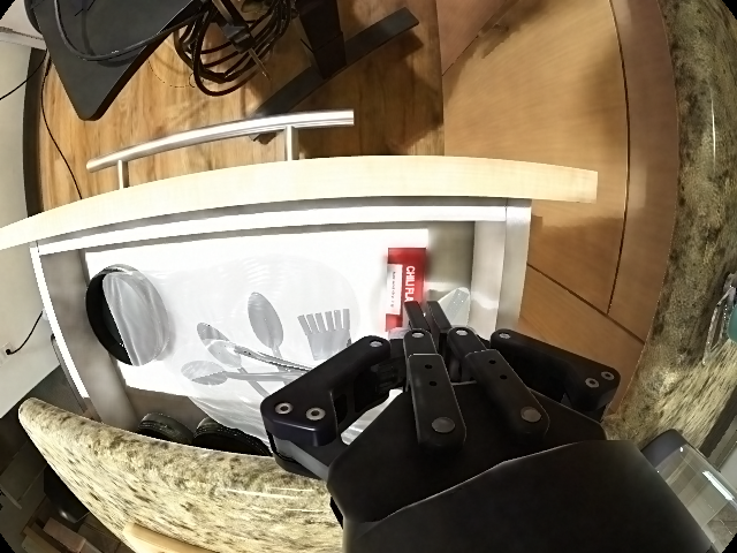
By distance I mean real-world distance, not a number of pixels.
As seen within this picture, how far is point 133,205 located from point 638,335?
1.209ft

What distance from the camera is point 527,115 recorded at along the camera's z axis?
1.121 feet

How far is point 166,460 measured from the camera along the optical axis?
0.502 feet

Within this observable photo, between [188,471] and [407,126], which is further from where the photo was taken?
[407,126]

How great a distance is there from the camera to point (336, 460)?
0.068 m

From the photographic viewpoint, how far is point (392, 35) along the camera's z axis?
0.691m

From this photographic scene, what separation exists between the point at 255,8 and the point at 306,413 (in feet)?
1.452

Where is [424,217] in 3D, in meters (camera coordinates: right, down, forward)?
(0.031, -0.033, 0.167)

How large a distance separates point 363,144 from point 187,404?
0.816m

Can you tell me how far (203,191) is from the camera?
0.425 ft

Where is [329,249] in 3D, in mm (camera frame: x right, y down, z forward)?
(-28, -20, 225)

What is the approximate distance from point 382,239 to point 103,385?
1.102ft

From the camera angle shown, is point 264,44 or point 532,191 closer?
point 532,191

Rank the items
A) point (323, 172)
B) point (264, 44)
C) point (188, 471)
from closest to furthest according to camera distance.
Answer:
point (323, 172) < point (188, 471) < point (264, 44)

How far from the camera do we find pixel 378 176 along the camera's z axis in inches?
5.14

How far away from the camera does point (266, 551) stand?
0.175 m

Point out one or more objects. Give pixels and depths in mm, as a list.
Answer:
- black cord (150, 40): 149 mm

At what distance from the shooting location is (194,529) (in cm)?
16.8
